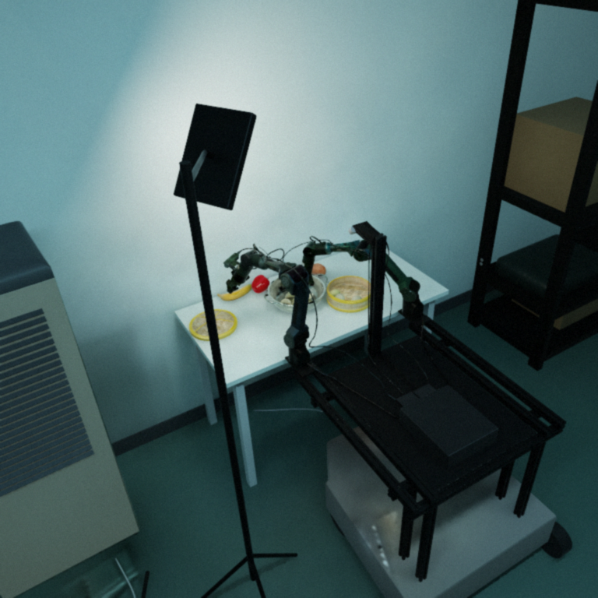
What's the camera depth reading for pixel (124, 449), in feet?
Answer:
Pixel (124, 449) sits about 9.9 ft away.
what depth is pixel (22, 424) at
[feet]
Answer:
Its depth is about 6.5 ft.
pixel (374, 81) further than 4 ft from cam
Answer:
yes
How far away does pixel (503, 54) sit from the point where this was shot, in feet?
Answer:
Around 10.0 ft.
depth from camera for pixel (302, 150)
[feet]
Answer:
That's 8.8 ft.
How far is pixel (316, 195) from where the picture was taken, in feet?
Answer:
9.4 ft or so.
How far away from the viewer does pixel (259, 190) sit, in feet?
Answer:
8.8 ft or so.
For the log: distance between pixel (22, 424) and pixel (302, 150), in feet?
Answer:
Roughly 5.4 ft in a straight line.
